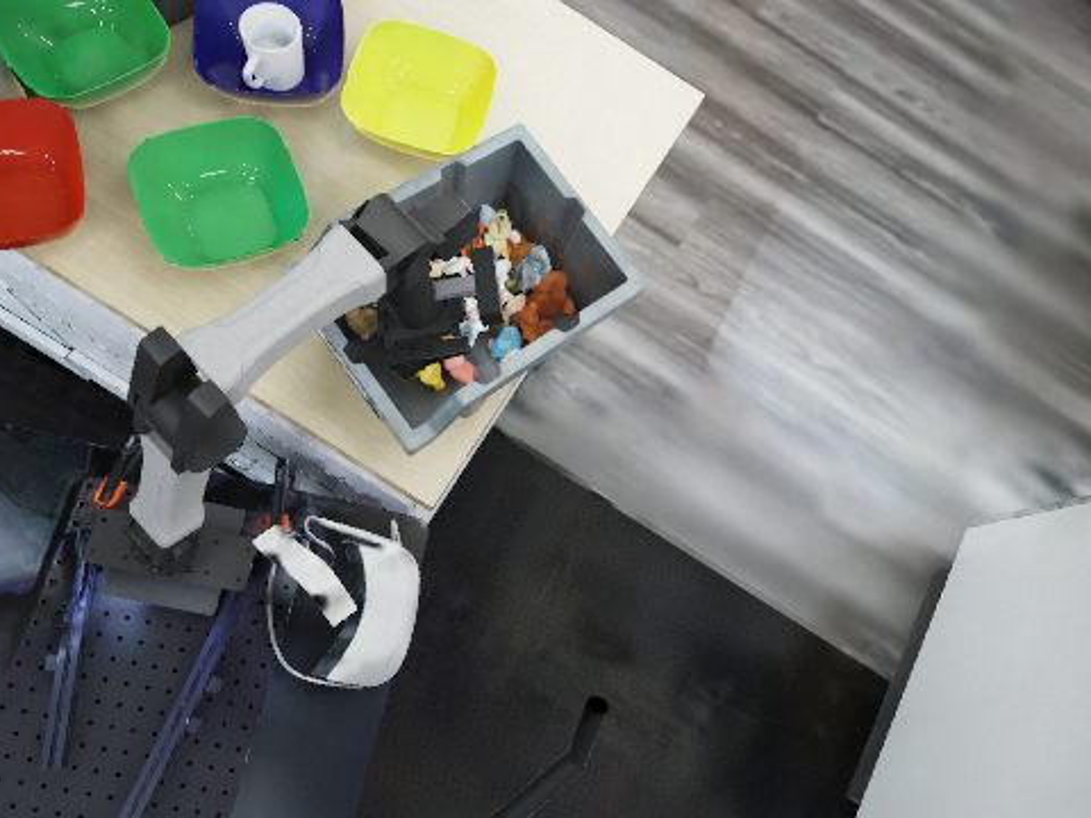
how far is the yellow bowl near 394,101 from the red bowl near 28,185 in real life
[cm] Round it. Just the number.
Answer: 50
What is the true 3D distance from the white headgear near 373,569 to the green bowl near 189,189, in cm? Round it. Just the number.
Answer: 57
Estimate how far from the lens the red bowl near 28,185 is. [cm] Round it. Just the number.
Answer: 106
